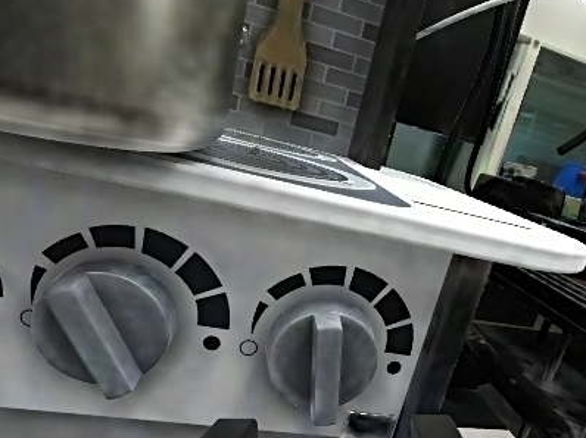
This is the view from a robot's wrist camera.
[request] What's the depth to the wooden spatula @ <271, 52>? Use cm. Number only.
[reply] 35.5
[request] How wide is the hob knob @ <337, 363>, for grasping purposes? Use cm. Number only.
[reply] 4.1
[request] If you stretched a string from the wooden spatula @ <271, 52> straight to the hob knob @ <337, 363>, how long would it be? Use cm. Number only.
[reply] 30.7
